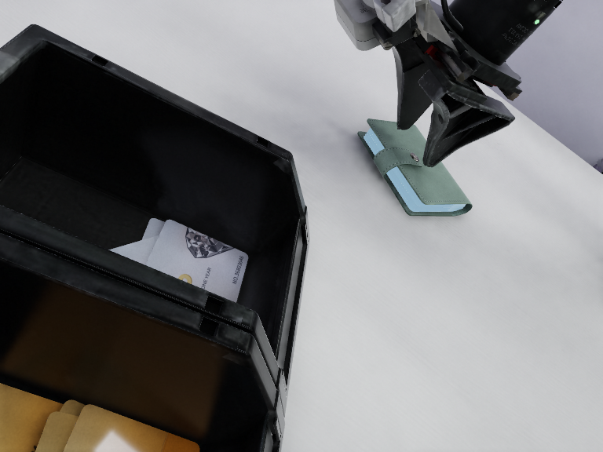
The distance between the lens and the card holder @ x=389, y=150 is forty-seven centimetres.
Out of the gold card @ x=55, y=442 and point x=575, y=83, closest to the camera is the gold card @ x=55, y=442.
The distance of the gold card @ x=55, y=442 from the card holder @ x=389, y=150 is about thirty-five centimetres.
